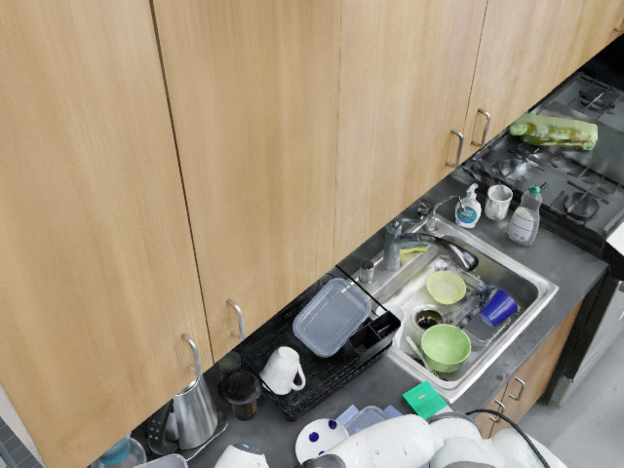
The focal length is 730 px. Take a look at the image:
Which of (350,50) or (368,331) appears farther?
(368,331)

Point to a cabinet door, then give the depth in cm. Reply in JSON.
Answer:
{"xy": [399, 48], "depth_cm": 133.3}

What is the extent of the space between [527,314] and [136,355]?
1.30 metres

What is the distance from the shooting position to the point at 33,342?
39.73 inches

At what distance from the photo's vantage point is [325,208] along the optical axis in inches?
56.09

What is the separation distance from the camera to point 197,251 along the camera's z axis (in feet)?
3.88

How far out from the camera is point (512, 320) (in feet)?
7.45

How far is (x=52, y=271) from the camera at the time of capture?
0.97 meters

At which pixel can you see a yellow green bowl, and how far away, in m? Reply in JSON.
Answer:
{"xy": [445, 281], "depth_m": 2.370}

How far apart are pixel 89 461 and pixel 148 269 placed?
39.3cm

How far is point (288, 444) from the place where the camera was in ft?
6.05

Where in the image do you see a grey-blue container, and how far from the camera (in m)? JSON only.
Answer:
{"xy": [345, 318], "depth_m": 1.961}

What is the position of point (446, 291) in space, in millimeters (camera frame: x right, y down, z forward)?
(432, 184, 2348)

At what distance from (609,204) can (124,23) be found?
193.9cm

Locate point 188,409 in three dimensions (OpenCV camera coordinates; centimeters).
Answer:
(-29.0, 41.1, 171.2)

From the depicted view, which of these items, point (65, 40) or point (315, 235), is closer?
point (65, 40)

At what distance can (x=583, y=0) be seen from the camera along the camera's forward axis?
6.183 ft

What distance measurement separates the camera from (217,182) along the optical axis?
113.4 centimetres

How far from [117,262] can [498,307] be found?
140.2cm

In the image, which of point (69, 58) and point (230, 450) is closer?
point (69, 58)
